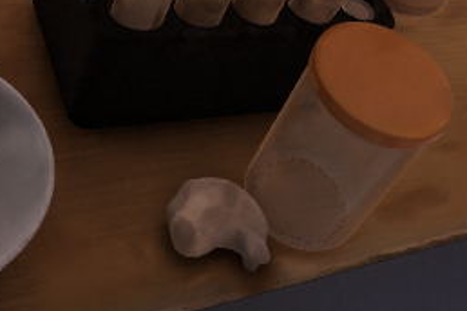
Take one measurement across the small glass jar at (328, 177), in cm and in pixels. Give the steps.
Real size ≈ 7.7 cm
Opposite edges: (266, 136), (372, 207)
Size in pixels = sqrt((372 - 266)^2 + (207 - 136)^2) = 128 px
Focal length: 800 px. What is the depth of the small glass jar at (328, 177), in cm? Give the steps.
Depth = focal length * real size / size in pixels = 800 * 7.7 / 128 = 48.1 cm
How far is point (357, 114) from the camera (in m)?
0.412
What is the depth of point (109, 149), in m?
0.492
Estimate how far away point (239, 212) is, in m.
0.476
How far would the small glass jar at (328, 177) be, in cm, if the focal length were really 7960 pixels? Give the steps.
Depth = focal length * real size / size in pixels = 7960 * 7.7 / 128 = 478.8 cm
